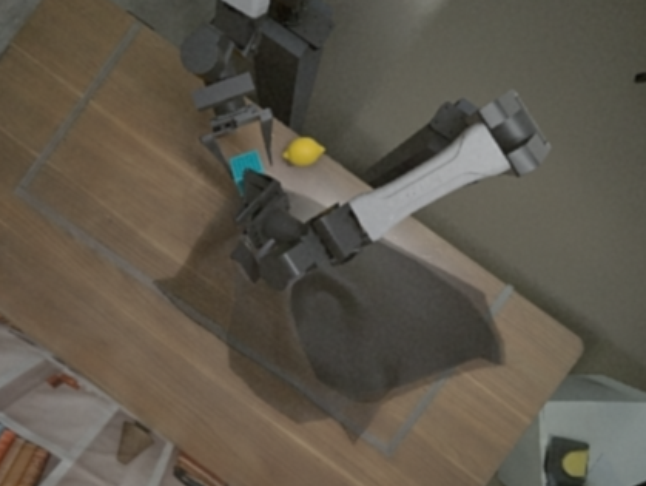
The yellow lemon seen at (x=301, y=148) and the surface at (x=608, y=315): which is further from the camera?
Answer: surface at (x=608, y=315)
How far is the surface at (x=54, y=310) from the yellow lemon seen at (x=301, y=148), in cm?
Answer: 66.9
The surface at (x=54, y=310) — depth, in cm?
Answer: 73.7
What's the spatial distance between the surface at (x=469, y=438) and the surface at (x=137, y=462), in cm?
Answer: 71.5
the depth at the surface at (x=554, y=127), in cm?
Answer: 186.5
